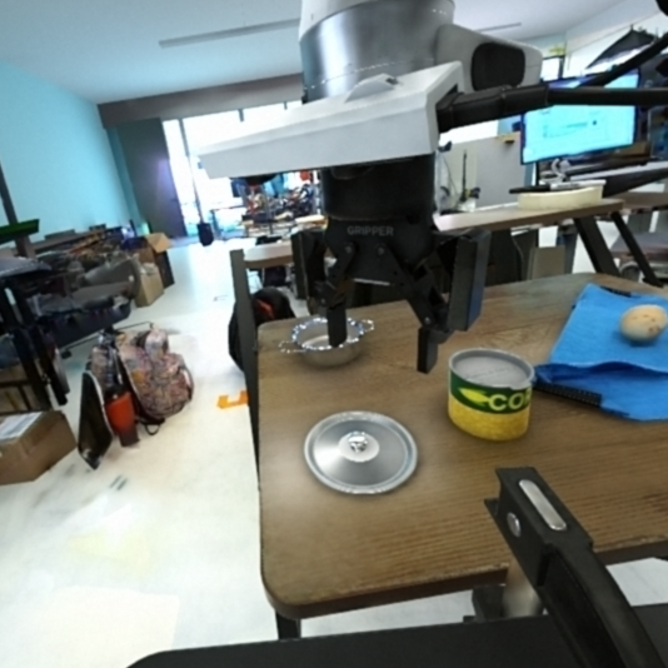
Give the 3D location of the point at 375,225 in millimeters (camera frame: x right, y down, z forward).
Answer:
(25, -77, 234)

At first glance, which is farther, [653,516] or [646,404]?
[646,404]

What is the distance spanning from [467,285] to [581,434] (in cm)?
20.6

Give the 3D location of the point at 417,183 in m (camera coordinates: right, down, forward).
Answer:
(0.046, -0.092, 0.205)

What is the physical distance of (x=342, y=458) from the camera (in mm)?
311

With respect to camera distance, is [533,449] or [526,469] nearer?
[526,469]

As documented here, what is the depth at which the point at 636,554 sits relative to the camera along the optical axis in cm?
25.4

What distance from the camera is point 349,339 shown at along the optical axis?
1.689 feet

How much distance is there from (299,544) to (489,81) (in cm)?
30.9

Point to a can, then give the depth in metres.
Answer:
(478, 408), 0.322 metres

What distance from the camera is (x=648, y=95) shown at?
4.17 inches

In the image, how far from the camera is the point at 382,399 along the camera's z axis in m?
0.389

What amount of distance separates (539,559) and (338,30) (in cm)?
24.2

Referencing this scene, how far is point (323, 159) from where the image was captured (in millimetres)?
140

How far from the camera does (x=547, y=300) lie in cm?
59.8

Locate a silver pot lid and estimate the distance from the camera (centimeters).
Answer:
[369, 454], 31.4 centimeters

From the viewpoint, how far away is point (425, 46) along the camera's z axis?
168 millimetres

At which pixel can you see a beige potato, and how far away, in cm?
(649, 317), 43.2 cm

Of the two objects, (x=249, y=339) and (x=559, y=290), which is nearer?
(x=249, y=339)

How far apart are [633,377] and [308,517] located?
1.156ft
